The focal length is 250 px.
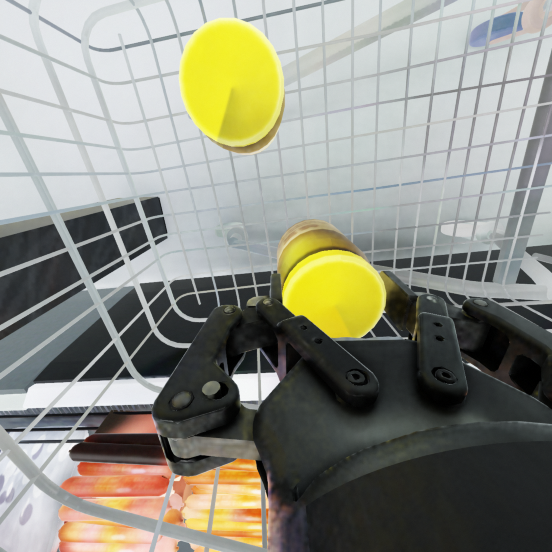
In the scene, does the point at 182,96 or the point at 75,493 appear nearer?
the point at 182,96

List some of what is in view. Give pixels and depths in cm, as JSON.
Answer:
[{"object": "metal shopping cart", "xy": [521, 231], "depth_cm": 32.6}, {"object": "jar", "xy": [246, 86], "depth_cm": 15.0}]

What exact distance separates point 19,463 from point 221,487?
0.352 metres

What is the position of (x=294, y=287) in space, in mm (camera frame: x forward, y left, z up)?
(145, -11, -7)

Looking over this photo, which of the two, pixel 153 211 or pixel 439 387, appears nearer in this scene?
pixel 439 387

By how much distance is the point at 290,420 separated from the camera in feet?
0.214

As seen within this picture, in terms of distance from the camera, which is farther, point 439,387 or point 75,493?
point 75,493

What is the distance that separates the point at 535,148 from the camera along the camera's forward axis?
0.287 m

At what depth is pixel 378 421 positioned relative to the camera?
6.4 centimetres

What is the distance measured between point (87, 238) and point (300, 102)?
0.413 metres

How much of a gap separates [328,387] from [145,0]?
0.992 feet

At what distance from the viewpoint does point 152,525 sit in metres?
0.137

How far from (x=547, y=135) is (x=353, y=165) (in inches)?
8.37

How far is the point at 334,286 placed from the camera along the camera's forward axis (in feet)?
0.479

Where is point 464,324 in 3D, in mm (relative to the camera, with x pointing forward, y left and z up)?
(111, -85, -22)

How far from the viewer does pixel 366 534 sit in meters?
0.031

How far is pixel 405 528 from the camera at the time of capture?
0.030 metres

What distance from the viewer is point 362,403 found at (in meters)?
0.066
